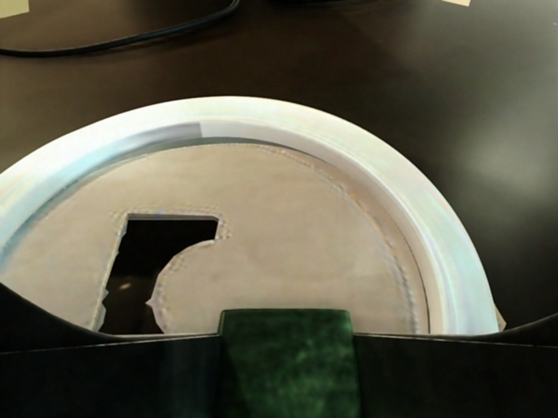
Operator: Tell me if the long cable located at <100, 48> is beyond 40 centimeters from the camera.
Robot: No.
Operator: Which has the larger depth value, the spot at pixel <336, 369> or the spot at pixel <310, 104>?
Robot: The spot at pixel <310, 104>.
Operator: Can you tell how far the spot at pixel <31, 401> is from the camera, in centimetres?
Robot: 2.6 centimeters.
Operator: Compared to the spot at pixel <385, 266>, how much farther from the lens is the spot at pixel <176, 8>, in centimetres?
Robot: 14.4 centimeters.
Operator: Can you tell how far the spot at pixel <464, 47> is from the camera, in centimetres?
Robot: 26.5 centimeters.
Operator: distance camera the spot at pixel <513, 109>
Answer in centimetres.
Robot: 22.8 centimeters.
Operator: Please give distance of the spot at pixel <176, 8> from the long cable located at <100, 48>. Answer in centimetres.
Robot: 6.8 centimeters.
